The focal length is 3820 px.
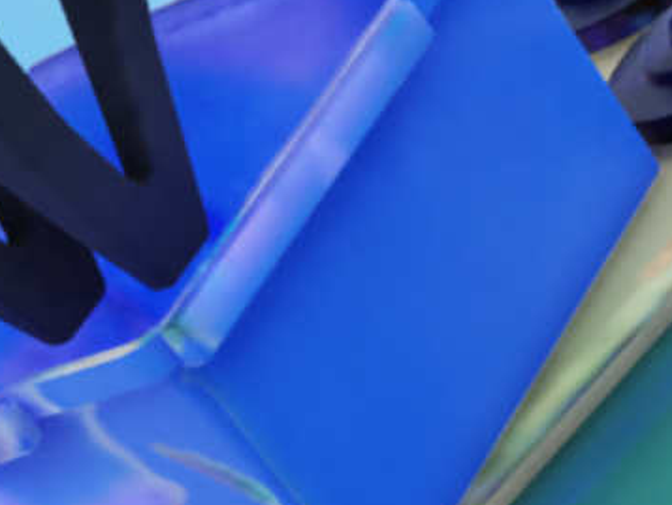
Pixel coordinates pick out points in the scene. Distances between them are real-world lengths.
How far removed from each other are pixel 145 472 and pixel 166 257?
0.132 ft

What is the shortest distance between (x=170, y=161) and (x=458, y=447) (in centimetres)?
6.0

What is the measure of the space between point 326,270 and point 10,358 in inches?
4.88

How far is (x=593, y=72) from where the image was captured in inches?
23.25

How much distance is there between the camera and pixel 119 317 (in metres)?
0.66

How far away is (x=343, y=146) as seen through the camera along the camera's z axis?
0.53 m

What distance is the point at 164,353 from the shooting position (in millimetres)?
505

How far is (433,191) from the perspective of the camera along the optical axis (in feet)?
1.82

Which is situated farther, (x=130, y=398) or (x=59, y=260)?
(x=59, y=260)

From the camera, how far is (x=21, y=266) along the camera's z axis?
0.56 metres

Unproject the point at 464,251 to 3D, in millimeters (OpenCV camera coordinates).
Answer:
(19, 0, 557)

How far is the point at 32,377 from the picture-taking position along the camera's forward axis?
51.8 cm

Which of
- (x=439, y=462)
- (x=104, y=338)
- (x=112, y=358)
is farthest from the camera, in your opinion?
(x=104, y=338)

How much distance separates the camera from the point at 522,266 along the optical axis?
1.858ft

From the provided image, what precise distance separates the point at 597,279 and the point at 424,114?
0.04m

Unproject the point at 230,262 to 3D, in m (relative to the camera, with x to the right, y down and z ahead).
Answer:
(-0.014, 0.001, 0.511)

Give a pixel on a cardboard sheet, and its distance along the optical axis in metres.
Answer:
[631,289], 0.569 metres

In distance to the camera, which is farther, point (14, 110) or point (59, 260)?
point (59, 260)
